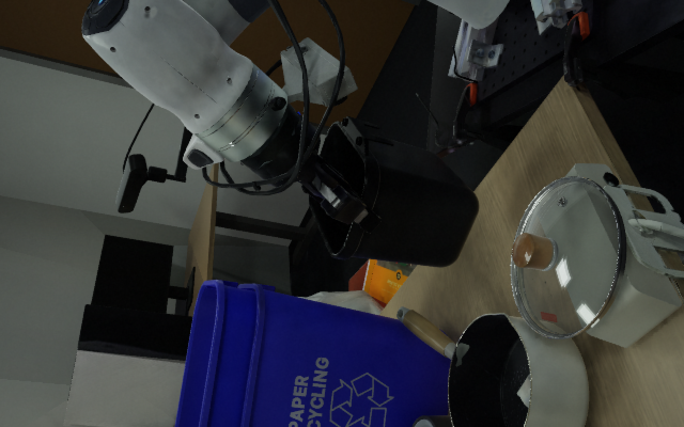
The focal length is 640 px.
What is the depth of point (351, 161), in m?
0.882
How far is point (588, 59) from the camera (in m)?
0.809
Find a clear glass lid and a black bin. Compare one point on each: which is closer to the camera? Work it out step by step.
Clear glass lid: at (559, 249), depth: about 64.1 cm
Black bin: at (406, 183), depth: about 72.3 cm
Comparison: 64.1 < 72.3
Closer to the camera: clear glass lid
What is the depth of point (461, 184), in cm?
77.4
